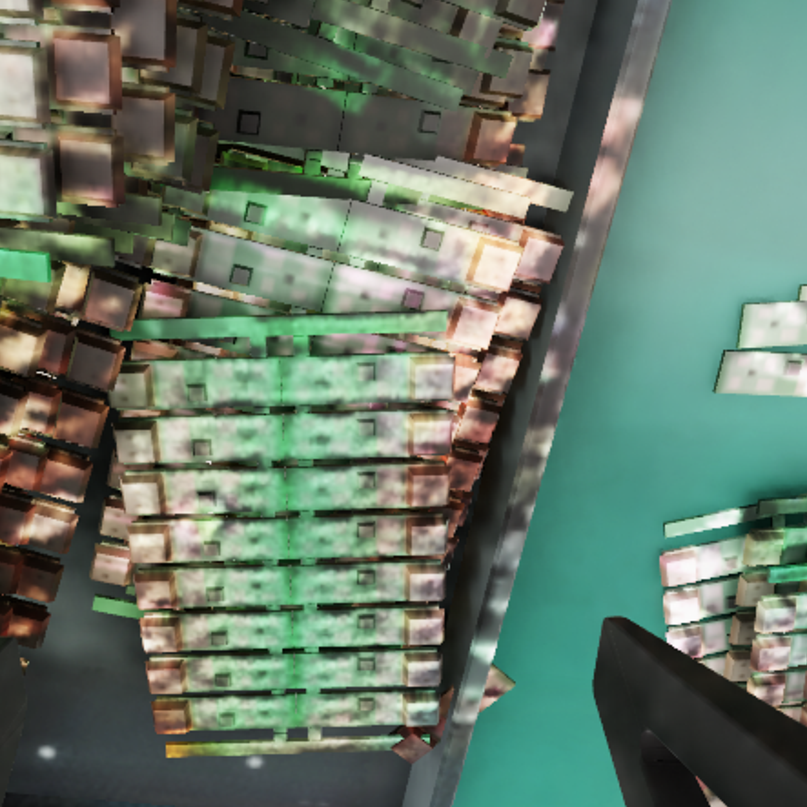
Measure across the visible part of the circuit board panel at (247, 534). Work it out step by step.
True size ≈ 6.5 cm
Endpoints: (127, 538), (447, 529)
Size in pixels = √((447 − 127)² + (538 − 529)²) = 320 px
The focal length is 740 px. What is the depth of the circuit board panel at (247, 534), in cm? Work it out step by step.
Depth = focal length × true size ÷ size in pixels = 740 × 6.5 ÷ 320 = 15.0 cm
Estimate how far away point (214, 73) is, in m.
0.099
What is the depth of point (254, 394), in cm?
14.1
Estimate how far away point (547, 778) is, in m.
0.206
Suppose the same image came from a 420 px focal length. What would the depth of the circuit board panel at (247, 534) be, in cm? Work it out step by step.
Depth = focal length × true size ÷ size in pixels = 420 × 6.5 ÷ 320 = 8.5 cm
